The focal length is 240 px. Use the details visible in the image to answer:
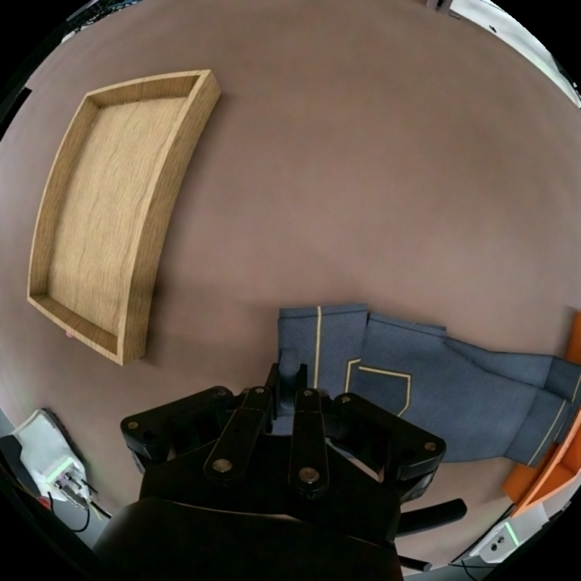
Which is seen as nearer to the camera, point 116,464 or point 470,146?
point 470,146

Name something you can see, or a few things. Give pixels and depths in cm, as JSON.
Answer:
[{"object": "box", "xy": [99, 155], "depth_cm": 20.9}]

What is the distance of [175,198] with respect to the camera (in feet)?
0.685

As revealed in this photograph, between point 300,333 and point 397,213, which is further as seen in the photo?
point 397,213

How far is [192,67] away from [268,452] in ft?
1.258

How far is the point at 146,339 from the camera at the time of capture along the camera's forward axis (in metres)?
0.223

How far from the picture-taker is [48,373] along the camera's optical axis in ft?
0.802

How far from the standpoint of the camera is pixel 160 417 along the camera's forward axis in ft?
0.267

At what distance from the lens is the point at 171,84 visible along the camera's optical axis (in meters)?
0.176

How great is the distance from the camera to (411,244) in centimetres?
20.1

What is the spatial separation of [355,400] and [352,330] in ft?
0.291

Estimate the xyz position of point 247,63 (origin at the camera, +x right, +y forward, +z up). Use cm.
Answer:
(-5.2, 19.6, 27.0)

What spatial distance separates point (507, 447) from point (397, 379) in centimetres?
26.6

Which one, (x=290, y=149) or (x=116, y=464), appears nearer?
(x=290, y=149)

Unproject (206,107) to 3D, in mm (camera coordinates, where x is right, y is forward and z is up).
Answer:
(-87, 190, 188)

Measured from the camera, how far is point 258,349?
216 mm

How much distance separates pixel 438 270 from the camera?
0.659 ft

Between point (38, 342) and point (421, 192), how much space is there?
1.905ft
